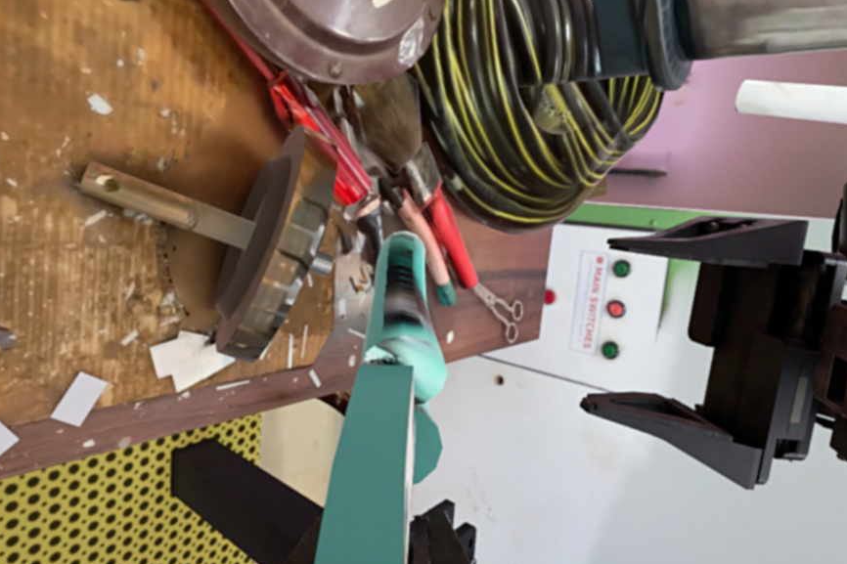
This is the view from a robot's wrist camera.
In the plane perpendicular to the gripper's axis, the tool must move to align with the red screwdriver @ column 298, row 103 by 65 mm left and 43 mm up.
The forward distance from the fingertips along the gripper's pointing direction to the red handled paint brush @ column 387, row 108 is 339 mm.
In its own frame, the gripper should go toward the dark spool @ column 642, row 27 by 170 mm right and 87 mm up.
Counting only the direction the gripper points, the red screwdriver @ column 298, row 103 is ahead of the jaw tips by 286 mm.
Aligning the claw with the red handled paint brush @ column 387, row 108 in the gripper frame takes 13 mm left and 34 mm up.
